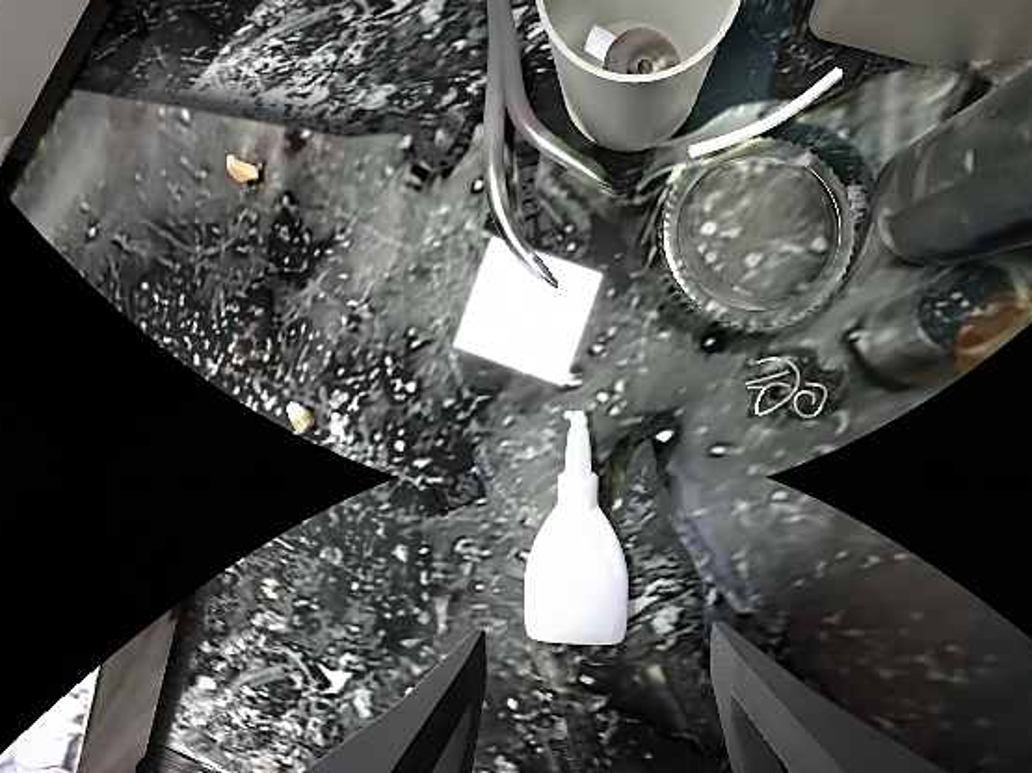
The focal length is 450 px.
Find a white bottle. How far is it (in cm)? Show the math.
Pixel: (590, 612)
Edges: (576, 512), (576, 644)
Size in the image = 644 - 512 = 132 px
True size ≈ 5.0 cm
Depth = focal length · true size / size in the image = 450 · 5.0 / 132 = 17.0 cm
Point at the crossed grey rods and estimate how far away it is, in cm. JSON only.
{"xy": [502, 64], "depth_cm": 18.0}
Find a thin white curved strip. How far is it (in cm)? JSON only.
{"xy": [781, 114], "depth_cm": 17.2}
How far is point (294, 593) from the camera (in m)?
0.194
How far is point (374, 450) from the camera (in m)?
0.192
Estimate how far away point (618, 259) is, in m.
0.186
